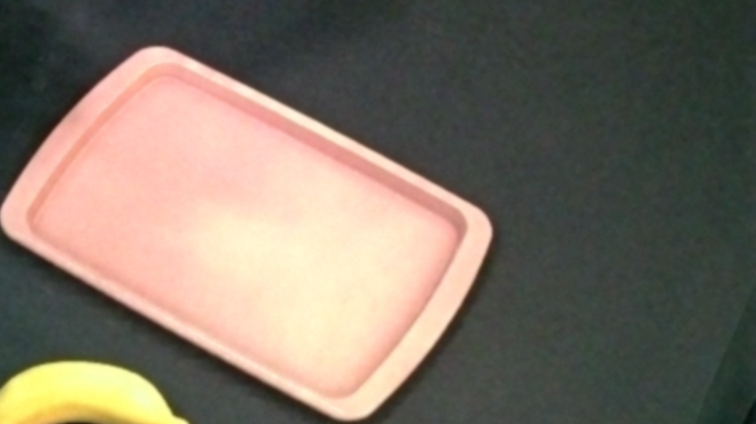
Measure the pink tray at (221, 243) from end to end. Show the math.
True size ≈ 22.6 cm
Edge pixels: (58, 124), (442, 333)
Size in pixels = √((442 - 58)² + (333 - 124)²) = 437 px
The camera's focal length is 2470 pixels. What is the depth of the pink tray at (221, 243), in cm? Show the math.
Distance = focal length × true size / size in pixels = 2470 × 22.6 / 437 = 127.7 cm
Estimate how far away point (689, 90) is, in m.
1.32
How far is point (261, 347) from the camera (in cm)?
120.1
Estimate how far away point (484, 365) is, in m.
1.21
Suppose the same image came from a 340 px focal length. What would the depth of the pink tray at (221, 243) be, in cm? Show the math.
Distance = focal length × true size / size in pixels = 340 × 22.6 / 437 = 17.6 cm
